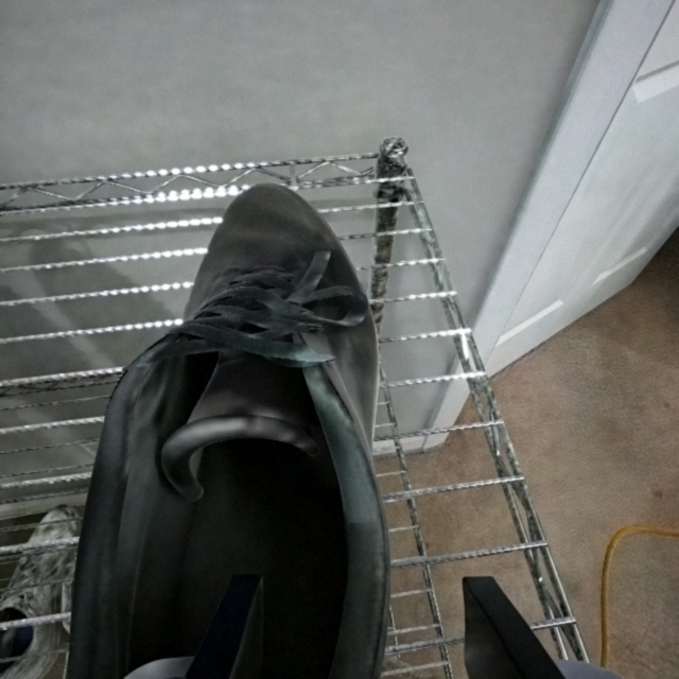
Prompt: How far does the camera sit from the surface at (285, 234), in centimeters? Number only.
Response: 23.1

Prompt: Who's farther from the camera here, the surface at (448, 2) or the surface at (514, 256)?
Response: surface at (514, 256)

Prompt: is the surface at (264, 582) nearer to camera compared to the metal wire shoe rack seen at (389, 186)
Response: yes

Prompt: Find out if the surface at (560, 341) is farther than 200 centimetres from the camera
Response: no

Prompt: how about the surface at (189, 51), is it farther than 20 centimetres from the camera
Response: yes

